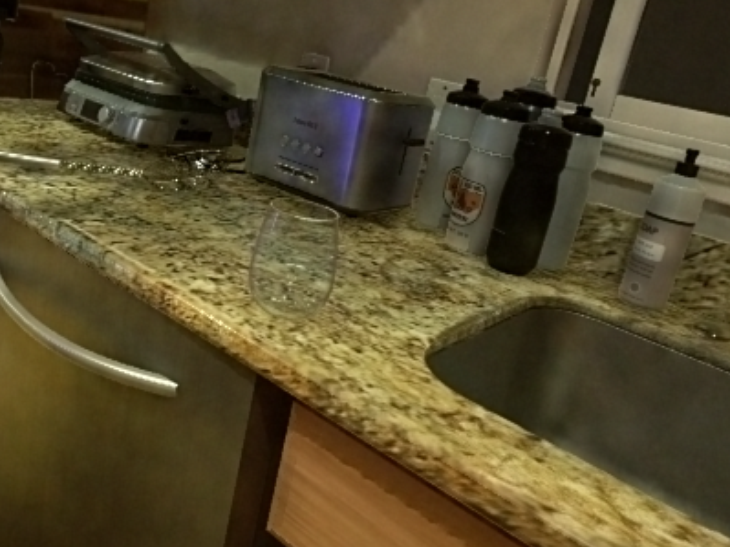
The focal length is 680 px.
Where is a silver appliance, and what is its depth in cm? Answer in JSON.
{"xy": [103, 94], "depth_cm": 130.1}
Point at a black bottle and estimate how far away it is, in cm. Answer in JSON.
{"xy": [504, 246], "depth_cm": 92.2}
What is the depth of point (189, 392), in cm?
67.9
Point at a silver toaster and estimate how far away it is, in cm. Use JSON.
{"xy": [370, 169], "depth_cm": 102.6}
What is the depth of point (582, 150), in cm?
94.4
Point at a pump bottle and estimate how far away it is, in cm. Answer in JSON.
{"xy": [674, 236], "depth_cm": 86.5}
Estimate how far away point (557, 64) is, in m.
1.101
